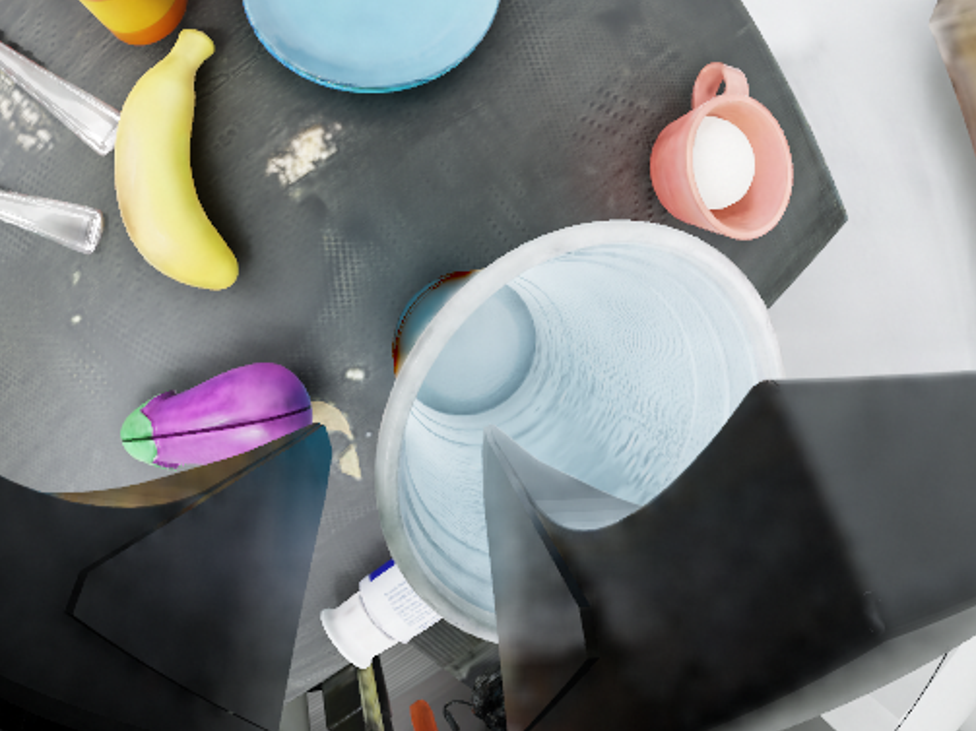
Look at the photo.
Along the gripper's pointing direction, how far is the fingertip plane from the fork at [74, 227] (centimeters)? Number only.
8.1
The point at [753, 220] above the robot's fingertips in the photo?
yes
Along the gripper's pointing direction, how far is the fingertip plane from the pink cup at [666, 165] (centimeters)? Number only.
12.0
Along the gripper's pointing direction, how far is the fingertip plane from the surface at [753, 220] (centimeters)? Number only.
11.0
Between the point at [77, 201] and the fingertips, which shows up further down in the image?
the fingertips
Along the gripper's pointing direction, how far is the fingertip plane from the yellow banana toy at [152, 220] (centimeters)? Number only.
6.5
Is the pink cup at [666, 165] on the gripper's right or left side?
right
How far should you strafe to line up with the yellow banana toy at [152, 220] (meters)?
0.087 to the left
